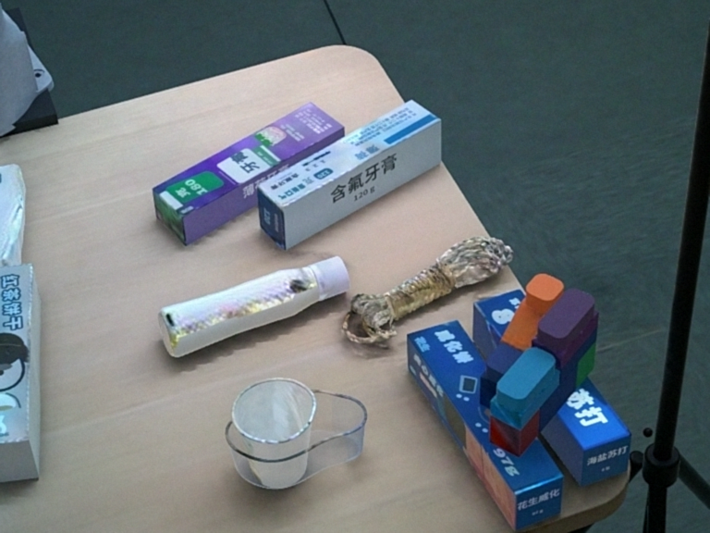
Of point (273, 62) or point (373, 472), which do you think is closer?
point (373, 472)

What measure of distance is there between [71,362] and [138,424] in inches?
4.19

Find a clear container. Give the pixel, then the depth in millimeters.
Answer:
(337, 416), 1685 millimeters

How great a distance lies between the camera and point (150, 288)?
1.837m

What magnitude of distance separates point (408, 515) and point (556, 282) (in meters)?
0.245

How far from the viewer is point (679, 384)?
5.388 feet

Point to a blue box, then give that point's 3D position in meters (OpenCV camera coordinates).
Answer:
(444,367), at (0.082, 0.093, 1.680)

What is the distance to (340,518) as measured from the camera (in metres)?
1.630

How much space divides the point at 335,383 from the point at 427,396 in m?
0.090

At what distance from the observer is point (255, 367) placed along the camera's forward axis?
175.8 centimetres

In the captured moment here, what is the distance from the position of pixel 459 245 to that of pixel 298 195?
16.9cm

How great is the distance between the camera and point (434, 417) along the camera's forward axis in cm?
170.8

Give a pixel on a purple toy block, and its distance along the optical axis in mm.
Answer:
(555, 329), 1584 mm

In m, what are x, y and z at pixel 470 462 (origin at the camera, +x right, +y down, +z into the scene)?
(0.105, 0.178, 1.667)

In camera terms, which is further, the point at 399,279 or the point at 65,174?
the point at 65,174

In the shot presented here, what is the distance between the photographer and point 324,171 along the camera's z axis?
6.100ft

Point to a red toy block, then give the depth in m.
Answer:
(515,439), 1.590 m

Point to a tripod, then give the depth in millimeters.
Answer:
[658, 465], 1711 millimeters

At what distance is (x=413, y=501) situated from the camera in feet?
5.384

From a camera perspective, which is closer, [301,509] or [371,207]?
[301,509]

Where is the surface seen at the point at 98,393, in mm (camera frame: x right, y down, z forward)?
(-243, 121, 1742)

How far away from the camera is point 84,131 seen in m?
2.007
